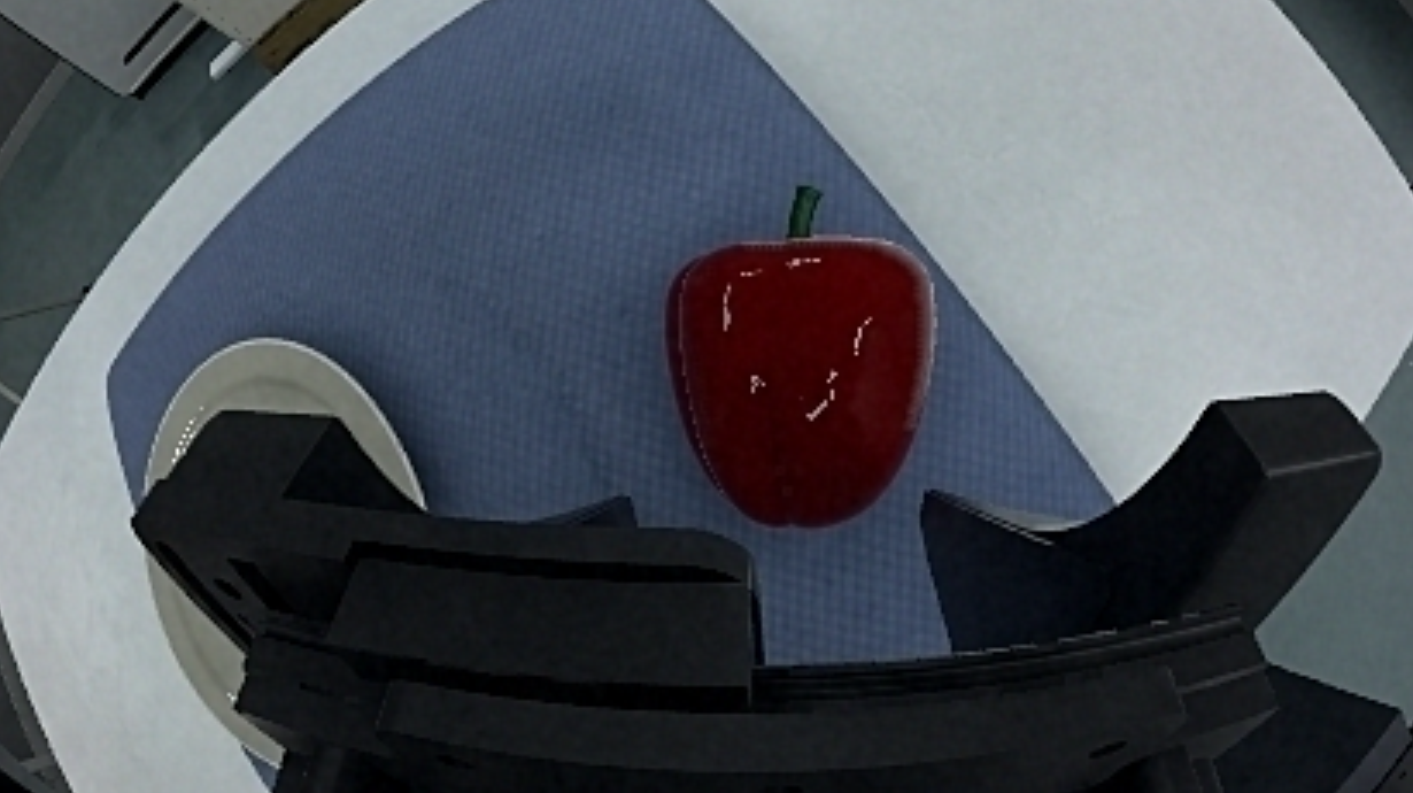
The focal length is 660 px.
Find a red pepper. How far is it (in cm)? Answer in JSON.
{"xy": [787, 339], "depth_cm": 16.5}
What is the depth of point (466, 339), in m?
0.237
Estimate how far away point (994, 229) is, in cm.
29.4
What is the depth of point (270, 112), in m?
0.312
